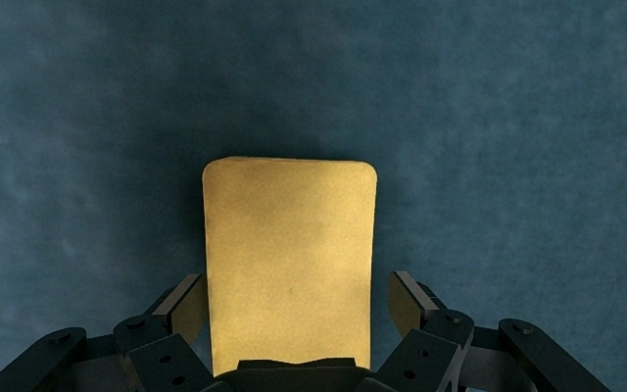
- What distance along the pointing axis separates the jaws from the surface at (494, 200)?
- 0.019 m
- Would a 0.028 m advance of the TCP along its approach vector fall short of the surface at (20, 305)?
A. No B. Yes
- A. No
- If we only count the gripper's forward direction, how far is the surface at (416, 108) from the fingertips?
A. 0.144 m B. 0.034 m C. 0.017 m D. 0.070 m
- C. 0.017 m
- How far apart sideways are the gripper tips and the surface at (416, 108), and in what direction?
A. left 0.060 m B. right 0.060 m
- B. right 0.060 m
